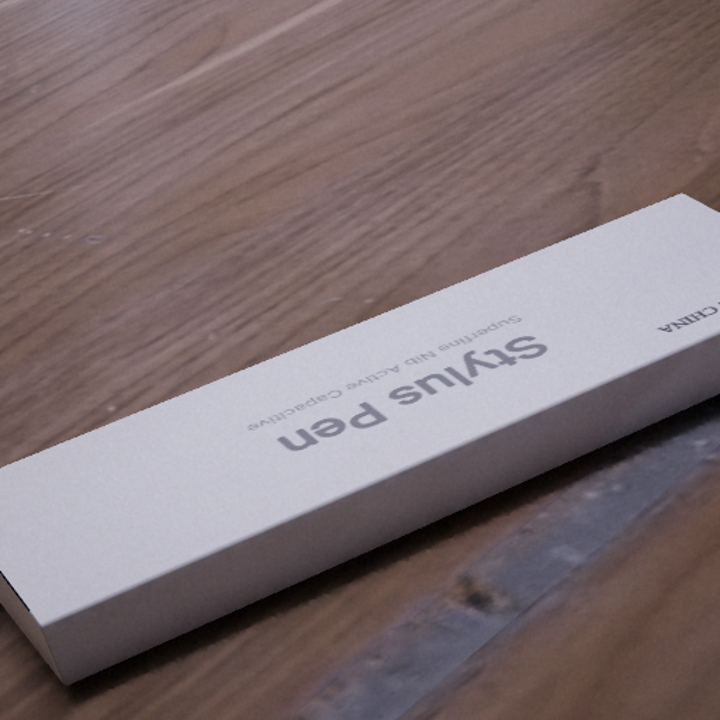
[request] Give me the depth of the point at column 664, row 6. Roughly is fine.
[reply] Approximately 28 inches.
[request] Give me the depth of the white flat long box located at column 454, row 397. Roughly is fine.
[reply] Approximately 20 inches.
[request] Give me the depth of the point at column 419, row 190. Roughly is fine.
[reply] Approximately 25 inches.
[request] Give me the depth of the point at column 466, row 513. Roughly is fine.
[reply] Approximately 19 inches.
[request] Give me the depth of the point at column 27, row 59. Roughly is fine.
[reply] Approximately 29 inches.
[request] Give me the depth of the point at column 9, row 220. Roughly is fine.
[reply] Approximately 25 inches.
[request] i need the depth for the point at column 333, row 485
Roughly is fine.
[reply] Maybe 19 inches.
